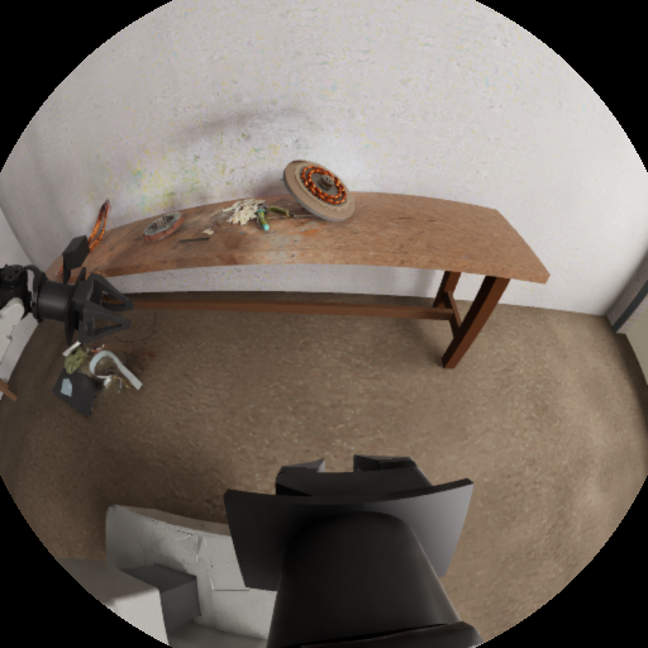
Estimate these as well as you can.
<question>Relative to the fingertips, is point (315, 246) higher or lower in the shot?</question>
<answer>In the shot, point (315, 246) appears higher than the fingertips.</answer>
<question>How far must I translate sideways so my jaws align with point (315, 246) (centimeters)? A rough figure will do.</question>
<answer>3cm to the left or so.</answer>
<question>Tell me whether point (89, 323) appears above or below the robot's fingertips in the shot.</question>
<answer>In the shot, point (89, 323) is above the robot's fingertips.</answer>
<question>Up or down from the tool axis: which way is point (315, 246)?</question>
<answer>It's up in the gripper's frame.</answer>
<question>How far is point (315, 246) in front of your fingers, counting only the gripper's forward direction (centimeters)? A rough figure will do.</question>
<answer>Looks like 30cm.</answer>
